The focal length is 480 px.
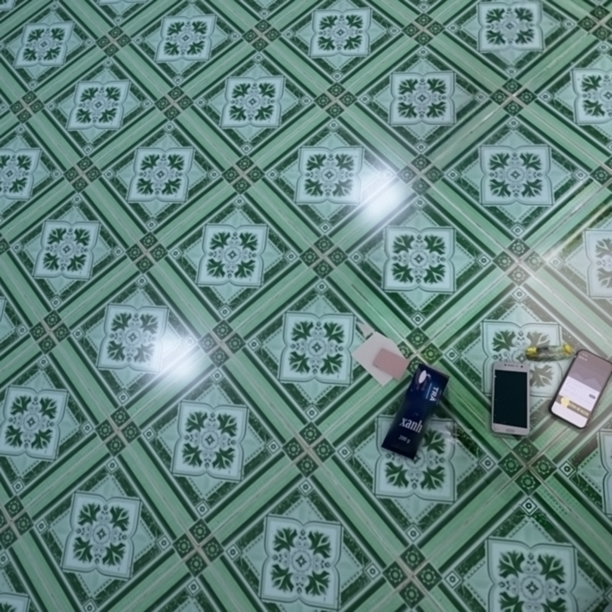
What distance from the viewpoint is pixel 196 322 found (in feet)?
3.758

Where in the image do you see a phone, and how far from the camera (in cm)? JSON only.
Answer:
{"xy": [513, 388], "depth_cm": 100.4}

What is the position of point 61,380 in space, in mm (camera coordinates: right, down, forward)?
(-583, 177, 1152)

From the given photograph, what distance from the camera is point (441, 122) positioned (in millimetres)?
1198

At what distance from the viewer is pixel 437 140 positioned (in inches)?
46.72

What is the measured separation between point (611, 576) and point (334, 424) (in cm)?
58.3

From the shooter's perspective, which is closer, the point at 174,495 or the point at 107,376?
the point at 174,495

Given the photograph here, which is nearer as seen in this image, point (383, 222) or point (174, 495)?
point (174, 495)

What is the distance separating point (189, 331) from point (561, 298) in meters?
0.838

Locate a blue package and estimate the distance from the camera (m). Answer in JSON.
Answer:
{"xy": [412, 404], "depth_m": 0.964}

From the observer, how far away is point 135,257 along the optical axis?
1.213 metres

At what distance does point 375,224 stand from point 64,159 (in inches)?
34.06

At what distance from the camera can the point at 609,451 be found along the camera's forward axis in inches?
37.74

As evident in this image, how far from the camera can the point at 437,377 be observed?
3.338 feet

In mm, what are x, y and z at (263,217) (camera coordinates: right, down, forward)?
(-104, -219, 1195)

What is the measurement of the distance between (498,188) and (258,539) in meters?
0.947

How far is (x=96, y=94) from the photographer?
1.366 meters

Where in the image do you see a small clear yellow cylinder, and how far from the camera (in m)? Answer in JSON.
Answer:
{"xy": [534, 353], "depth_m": 1.012}

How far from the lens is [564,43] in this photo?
1.211m
